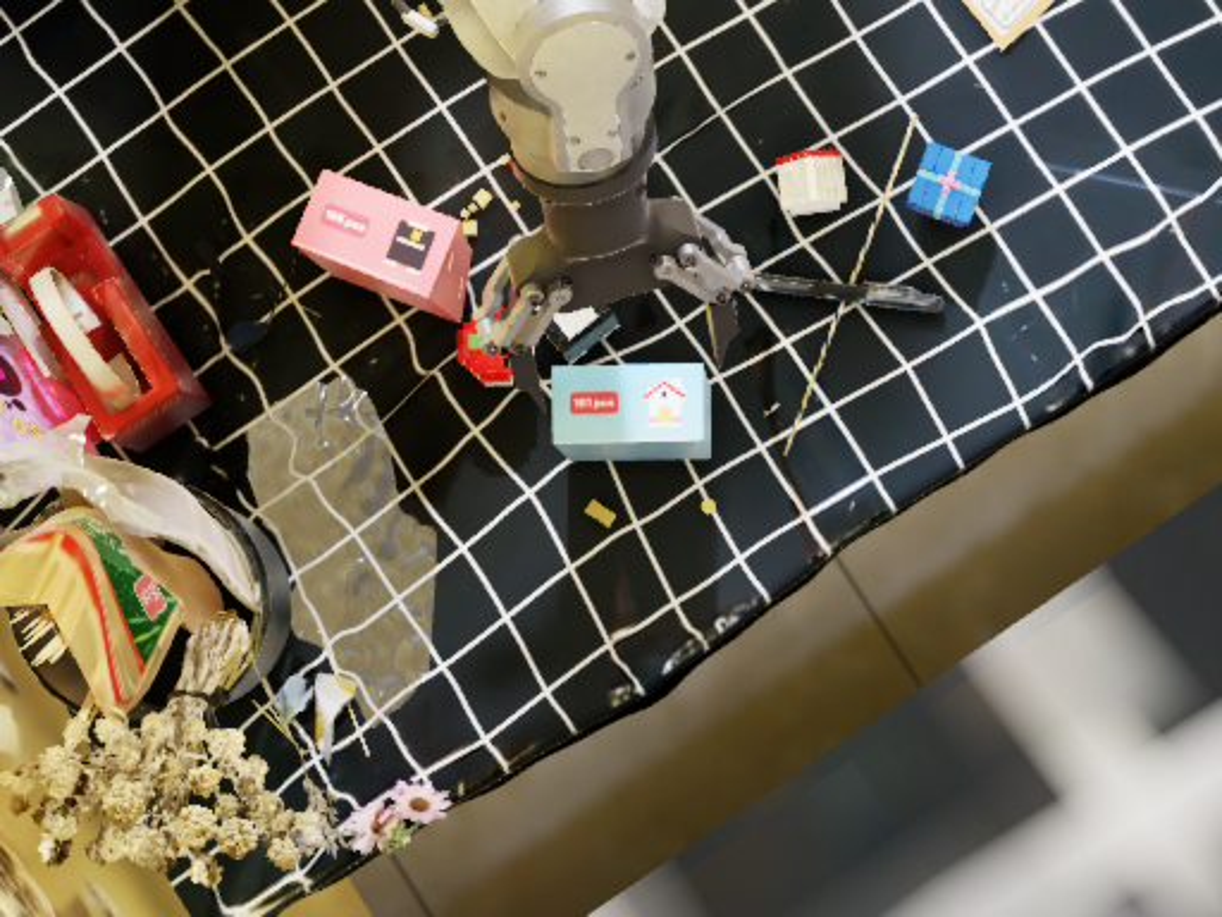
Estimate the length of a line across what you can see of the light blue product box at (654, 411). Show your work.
Physical size: about 8.6 cm
Opposite edges: (551, 411), (710, 411)
Size in pixels = 710 - 551 = 159 px
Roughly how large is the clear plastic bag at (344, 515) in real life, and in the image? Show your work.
Physical size: about 17.9 cm
Opposite edges: (306, 389), (401, 704)
Size in pixels = sqrt((401 - 306)^2 + (704 - 389)^2) = 329 px
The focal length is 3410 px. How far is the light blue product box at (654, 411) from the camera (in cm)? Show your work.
Distance = focal length * physical size / size in pixels = 3410 * 8.6 / 159 = 184.4 cm
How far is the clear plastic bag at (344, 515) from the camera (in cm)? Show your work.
Distance = focal length * physical size / size in pixels = 3410 * 17.9 / 329 = 185.5 cm
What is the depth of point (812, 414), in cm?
185.4
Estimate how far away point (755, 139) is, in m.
1.869
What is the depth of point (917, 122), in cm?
186.4
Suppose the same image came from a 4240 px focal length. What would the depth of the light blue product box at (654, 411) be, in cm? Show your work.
Distance = focal length * physical size / size in pixels = 4240 * 8.6 / 159 = 229.3 cm
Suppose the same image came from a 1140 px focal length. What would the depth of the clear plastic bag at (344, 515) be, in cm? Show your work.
Distance = focal length * physical size / size in pixels = 1140 * 17.9 / 329 = 62.0 cm
